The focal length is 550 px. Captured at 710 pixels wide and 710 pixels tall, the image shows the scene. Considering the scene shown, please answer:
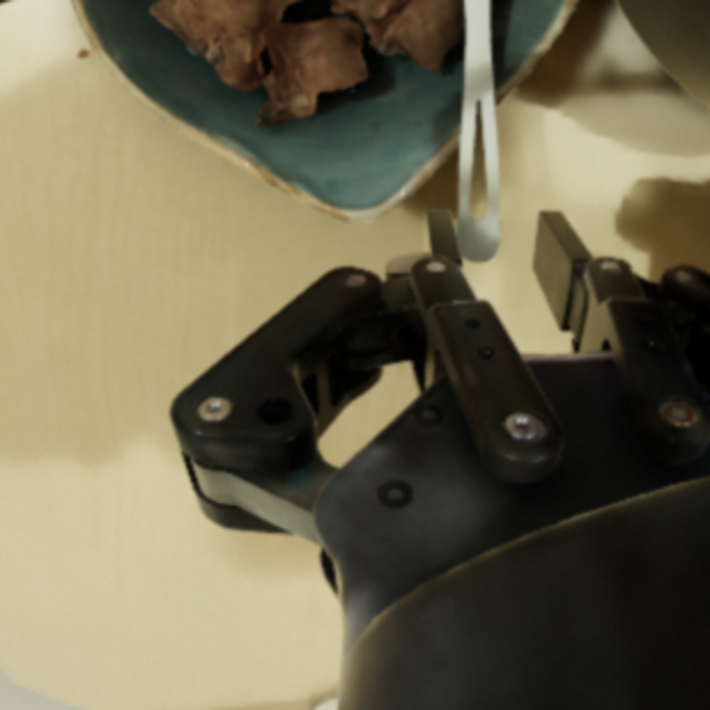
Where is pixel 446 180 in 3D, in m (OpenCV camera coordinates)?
(0.036, -0.067, 0.201)

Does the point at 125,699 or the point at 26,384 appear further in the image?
the point at 125,699

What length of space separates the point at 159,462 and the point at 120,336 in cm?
8.0

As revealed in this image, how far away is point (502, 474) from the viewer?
74 mm

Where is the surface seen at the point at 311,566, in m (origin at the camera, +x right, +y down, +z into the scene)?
(-0.028, 0.135, 0.330)

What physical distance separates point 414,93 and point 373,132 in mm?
21

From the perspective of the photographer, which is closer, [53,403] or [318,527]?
[318,527]

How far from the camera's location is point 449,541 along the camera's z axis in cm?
6.8

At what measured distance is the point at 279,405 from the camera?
89 mm

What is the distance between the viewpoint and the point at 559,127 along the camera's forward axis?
18.7cm

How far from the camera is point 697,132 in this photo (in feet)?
0.60

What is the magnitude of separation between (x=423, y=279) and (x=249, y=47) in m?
0.10

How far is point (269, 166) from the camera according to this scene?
164 mm

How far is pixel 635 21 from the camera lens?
0.488ft

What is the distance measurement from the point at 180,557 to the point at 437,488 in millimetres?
313

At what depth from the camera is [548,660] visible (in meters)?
0.04

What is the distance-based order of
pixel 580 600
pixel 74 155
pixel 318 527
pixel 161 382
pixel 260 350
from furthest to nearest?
pixel 161 382, pixel 74 155, pixel 260 350, pixel 318 527, pixel 580 600
